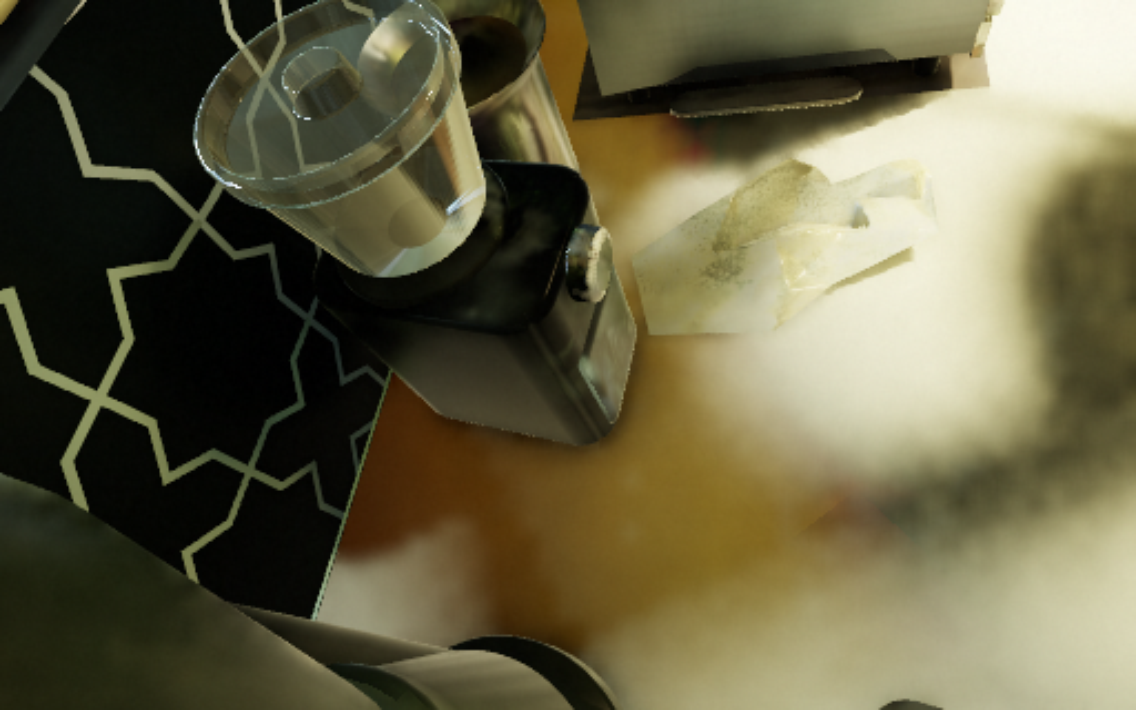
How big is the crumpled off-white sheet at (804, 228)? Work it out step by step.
Real size ≈ 22.5 cm
Edges: (648, 323), (918, 161)
Apparent size = √((918 - 648)² + (323 - 161)²) = 315 px
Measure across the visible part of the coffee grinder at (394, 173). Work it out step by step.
Real size ≈ 29.9 cm
Edges: (269, 26), (612, 428)
Apparent size = √((612 - 269)² + (428 - 26)²) = 528 px
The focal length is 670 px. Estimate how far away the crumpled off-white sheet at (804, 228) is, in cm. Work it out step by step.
Distance = focal length · real size / apparent size = 670 · 22.5 / 315 = 47.9 cm
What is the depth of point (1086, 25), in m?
0.537
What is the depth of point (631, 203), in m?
0.570
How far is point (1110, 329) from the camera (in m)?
0.424
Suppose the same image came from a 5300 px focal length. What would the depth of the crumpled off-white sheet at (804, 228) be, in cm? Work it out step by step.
Distance = focal length · real size / apparent size = 5300 · 22.5 / 315 = 378.6 cm
